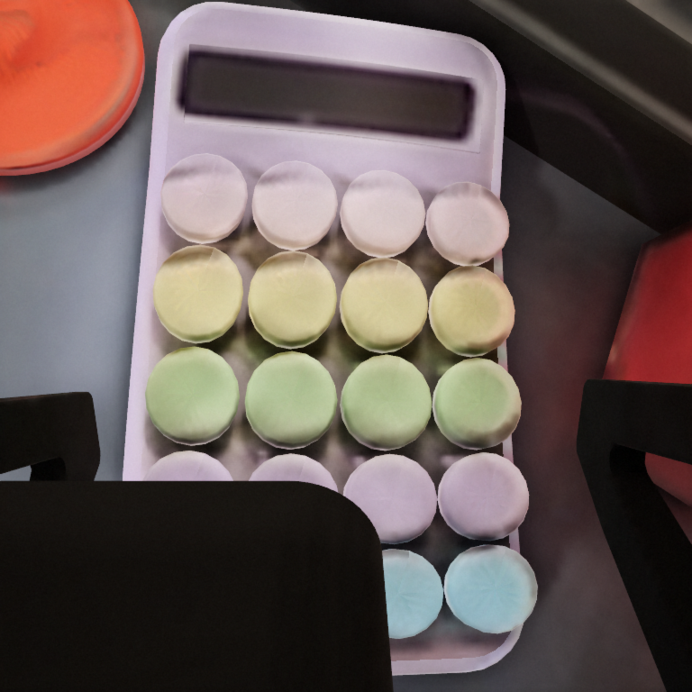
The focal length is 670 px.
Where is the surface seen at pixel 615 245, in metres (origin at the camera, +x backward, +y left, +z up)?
(-0.191, -0.077, 0.029)

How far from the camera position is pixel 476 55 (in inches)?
6.51

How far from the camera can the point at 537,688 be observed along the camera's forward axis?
157 mm

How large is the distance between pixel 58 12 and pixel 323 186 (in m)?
0.081

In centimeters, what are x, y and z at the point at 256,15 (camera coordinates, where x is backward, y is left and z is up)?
(-15.7, 2.1, 7.8)

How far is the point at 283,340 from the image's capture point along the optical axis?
0.140 meters

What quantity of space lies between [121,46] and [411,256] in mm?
90

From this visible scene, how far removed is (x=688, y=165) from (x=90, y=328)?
0.152 meters

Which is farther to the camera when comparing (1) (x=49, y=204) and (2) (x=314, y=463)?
(1) (x=49, y=204)

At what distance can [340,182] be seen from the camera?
0.158 m

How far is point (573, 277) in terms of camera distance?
18.5 cm

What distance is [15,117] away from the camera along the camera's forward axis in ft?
0.512

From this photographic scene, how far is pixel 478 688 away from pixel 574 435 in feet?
0.216

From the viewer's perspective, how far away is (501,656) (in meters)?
0.139

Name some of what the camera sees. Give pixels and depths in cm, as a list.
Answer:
- lilac calculator [286, 276]: 14.4 cm

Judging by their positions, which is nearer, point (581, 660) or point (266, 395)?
point (266, 395)

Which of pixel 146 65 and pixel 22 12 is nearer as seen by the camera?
pixel 22 12

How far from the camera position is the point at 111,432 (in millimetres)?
152
